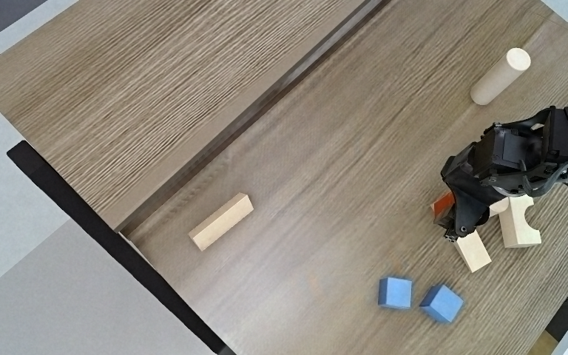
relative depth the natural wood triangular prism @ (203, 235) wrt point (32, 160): 9.8 cm.
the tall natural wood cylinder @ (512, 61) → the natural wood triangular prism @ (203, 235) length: 39.8 cm.
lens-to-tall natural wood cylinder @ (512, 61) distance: 54.1 cm.
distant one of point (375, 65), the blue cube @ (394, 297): Point (375, 65).
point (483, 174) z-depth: 35.9 cm.
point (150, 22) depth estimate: 45.3 cm.
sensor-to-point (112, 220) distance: 39.5 cm.
